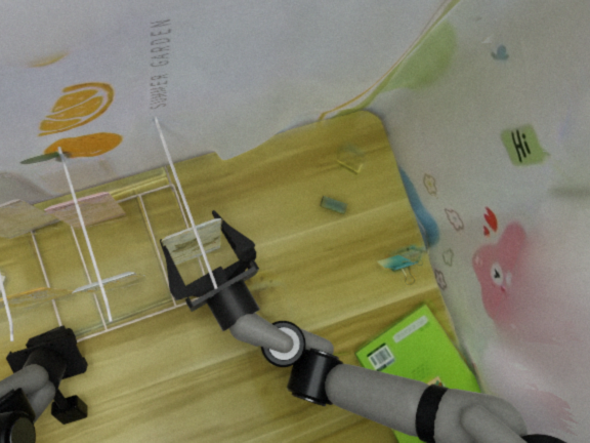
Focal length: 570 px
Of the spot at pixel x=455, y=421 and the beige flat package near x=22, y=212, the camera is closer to the spot at pixel x=455, y=421.
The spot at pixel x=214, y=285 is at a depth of 0.686 meters.
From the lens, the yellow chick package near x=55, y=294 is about 0.798 meters away.
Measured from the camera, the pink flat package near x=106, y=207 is 0.801 meters away.
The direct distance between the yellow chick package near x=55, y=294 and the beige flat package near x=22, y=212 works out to 0.132 meters.
